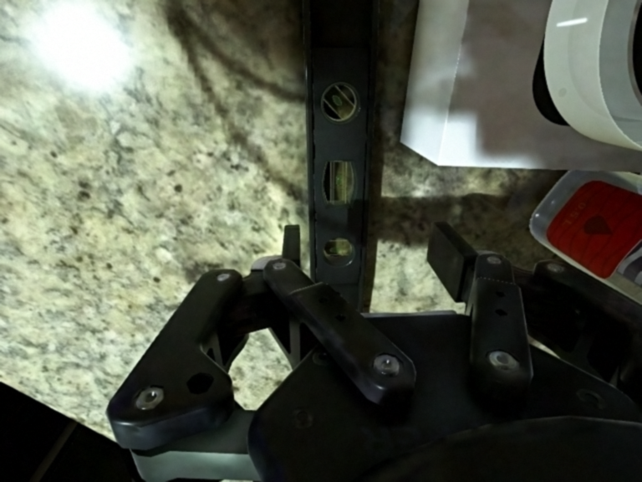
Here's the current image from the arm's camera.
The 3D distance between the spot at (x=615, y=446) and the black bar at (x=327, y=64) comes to 19.0 centimetres.
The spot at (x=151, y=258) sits 24.5 centimetres from the camera.
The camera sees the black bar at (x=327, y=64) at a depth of 18.4 centimetres.
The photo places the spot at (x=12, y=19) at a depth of 18.2 centimetres.
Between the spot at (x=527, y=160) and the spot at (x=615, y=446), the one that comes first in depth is the spot at (x=615, y=446).
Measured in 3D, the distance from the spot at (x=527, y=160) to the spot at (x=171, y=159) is 19.8 centimetres.
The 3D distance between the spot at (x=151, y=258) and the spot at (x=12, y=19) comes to 15.0 centimetres.
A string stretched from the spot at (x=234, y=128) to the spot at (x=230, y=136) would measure 0.6 centimetres.
